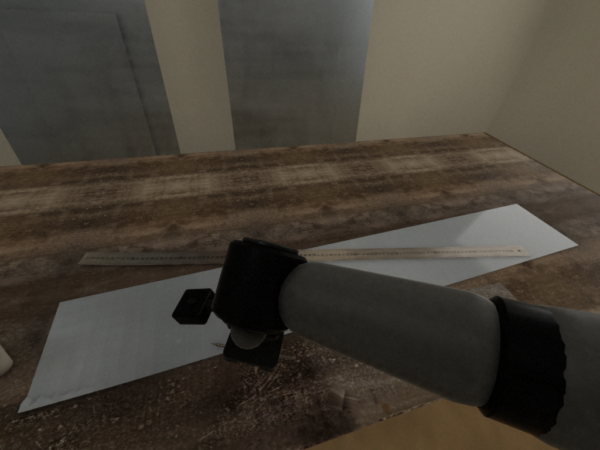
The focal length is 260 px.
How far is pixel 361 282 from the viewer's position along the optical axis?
6.42 inches

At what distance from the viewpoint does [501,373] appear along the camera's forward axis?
0.401 ft

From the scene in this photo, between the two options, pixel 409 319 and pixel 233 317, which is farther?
pixel 233 317

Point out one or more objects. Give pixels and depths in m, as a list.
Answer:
- steel ruler [353,255]: 0.625 m

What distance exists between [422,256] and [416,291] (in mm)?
534

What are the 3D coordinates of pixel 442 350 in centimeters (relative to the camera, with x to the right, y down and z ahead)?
(7.1, 6.2, 13.2)

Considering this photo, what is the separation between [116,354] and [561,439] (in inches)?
21.25

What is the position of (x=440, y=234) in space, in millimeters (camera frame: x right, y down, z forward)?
(374, 24, 703)

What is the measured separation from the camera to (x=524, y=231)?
729 millimetres

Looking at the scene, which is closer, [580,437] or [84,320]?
[580,437]

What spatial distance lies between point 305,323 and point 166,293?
45.6 centimetres

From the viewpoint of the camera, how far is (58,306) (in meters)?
0.494

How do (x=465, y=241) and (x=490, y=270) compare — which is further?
(x=465, y=241)

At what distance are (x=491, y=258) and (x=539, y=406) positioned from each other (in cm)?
64.4

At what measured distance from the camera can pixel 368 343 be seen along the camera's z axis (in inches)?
5.84

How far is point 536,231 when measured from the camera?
0.734 meters

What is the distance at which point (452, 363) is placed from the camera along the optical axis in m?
0.130

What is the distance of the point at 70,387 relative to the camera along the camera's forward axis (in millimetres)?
399
